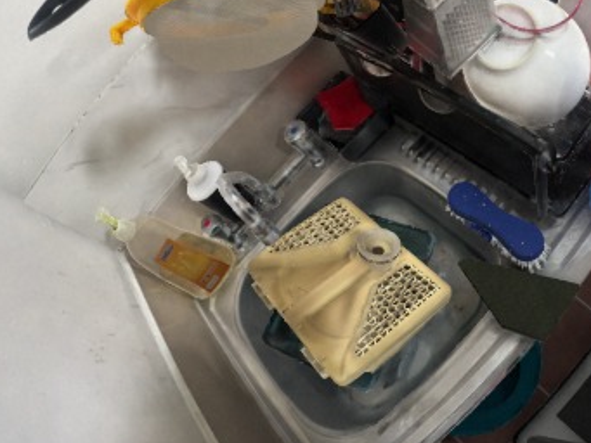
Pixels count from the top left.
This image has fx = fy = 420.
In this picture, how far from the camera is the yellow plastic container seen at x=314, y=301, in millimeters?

roughly 568 mm

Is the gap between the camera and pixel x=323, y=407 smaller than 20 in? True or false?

false

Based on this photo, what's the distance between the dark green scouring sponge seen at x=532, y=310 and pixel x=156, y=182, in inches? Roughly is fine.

roughly 23 in

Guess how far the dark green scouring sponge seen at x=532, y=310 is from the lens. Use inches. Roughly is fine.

roughly 18 in

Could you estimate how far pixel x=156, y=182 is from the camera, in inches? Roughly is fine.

roughly 26 in

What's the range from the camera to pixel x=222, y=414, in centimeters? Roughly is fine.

roughly 52 cm

